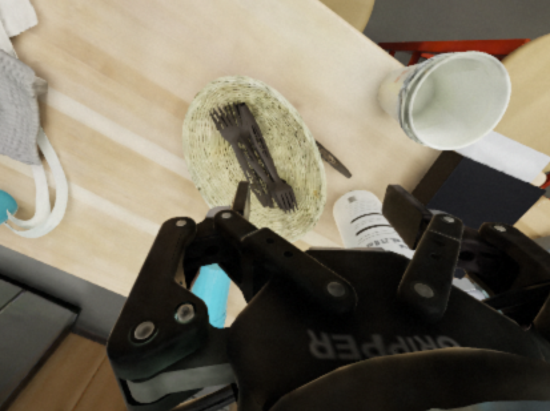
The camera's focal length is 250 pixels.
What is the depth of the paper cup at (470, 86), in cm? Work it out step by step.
Physical span ≈ 5.2 cm
Edge pixels: (447, 110), (485, 71)
Span in pixels = √((485 - 447)² + (110 - 71)²) = 54 px
Depth = focal length · physical span / span in pixels = 250 · 5.2 / 54 = 24.1 cm
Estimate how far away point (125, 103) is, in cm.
33.3
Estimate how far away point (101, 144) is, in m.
0.359
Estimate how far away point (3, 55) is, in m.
0.291
